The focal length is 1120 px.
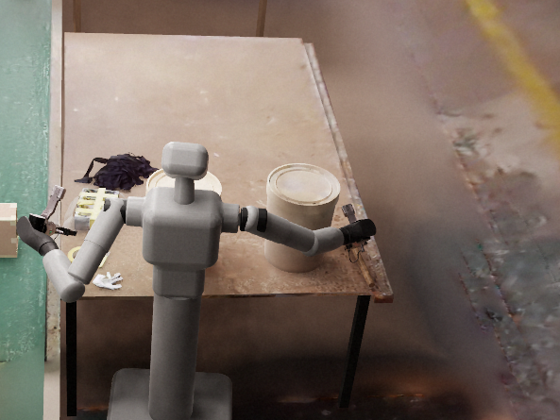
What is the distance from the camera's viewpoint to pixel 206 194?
12.417ft

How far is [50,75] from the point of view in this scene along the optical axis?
535.0 cm

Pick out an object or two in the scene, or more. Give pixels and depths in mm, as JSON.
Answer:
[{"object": "white glove", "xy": [104, 280], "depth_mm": 4185}]

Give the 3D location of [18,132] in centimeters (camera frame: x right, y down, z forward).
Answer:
(-115.3, -34.1, 493.5)

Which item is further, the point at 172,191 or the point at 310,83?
the point at 310,83

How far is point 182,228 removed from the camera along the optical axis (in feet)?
12.120

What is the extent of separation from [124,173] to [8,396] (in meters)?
1.301

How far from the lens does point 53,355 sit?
12.656 ft

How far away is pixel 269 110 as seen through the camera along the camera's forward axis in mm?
5336

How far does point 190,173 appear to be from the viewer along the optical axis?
365.0 centimetres

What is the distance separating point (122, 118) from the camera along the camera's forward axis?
514.3cm

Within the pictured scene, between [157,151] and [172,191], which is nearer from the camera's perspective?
[172,191]

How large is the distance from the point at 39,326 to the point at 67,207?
0.722 m

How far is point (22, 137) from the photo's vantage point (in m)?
4.908

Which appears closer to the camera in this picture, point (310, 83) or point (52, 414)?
point (52, 414)

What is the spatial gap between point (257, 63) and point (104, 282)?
6.260ft

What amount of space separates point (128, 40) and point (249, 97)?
78.9cm

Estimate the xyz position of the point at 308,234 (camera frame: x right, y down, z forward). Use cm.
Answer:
(9.9, 8.6, 392.8)
